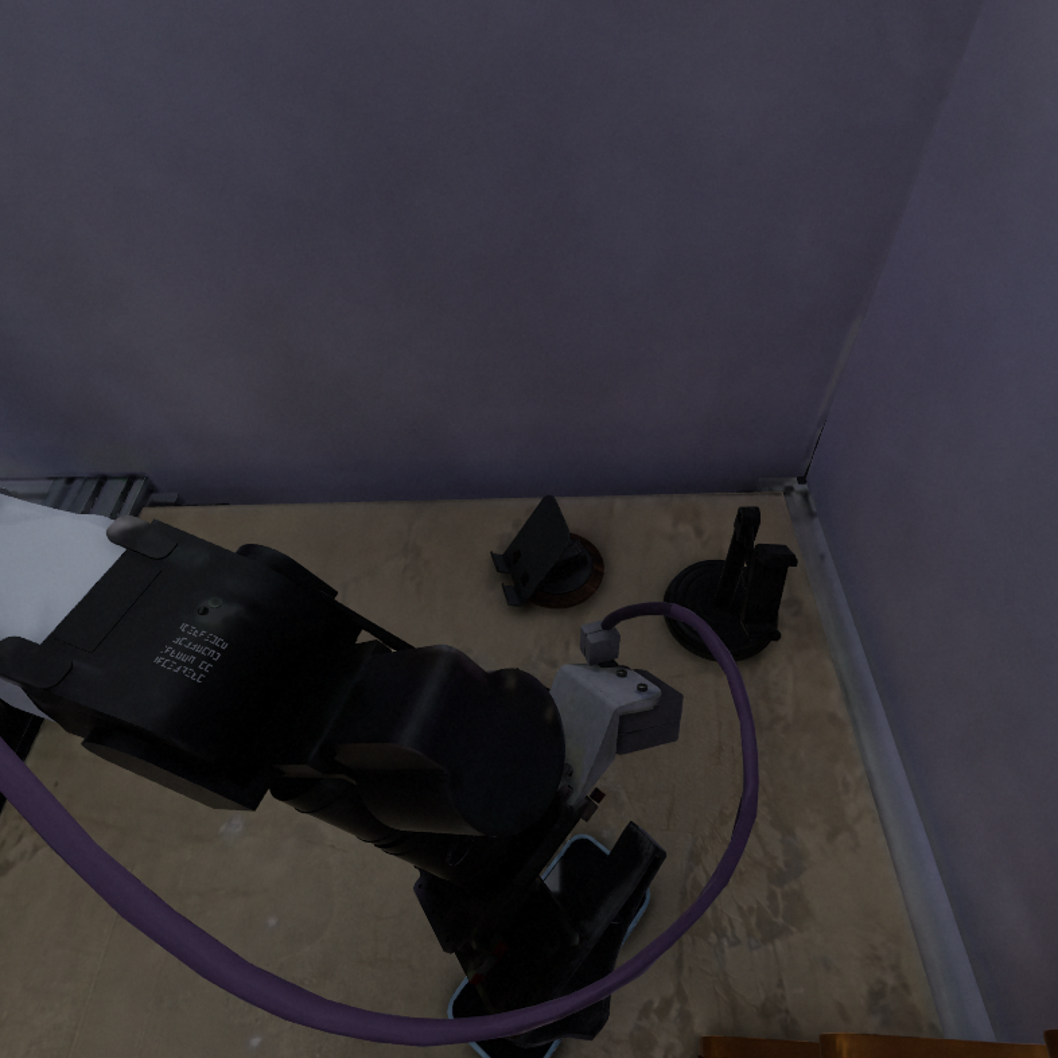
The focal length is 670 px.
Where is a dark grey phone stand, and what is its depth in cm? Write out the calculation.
Location: (563, 576)
Endpoints: (517, 534), (576, 605)
Apparent size = sqrt((576 - 517)**2 + (605 - 534)**2) = 92 px
Actual size ~ 9.3 cm
Depth = focal length * actual size / apparent size = 670 * 9.3 / 92 = 67.7 cm
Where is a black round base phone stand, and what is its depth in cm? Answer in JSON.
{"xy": [714, 584], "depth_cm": 66.3}
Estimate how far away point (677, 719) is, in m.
0.34
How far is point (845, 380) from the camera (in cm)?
68.2
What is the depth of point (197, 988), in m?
0.46
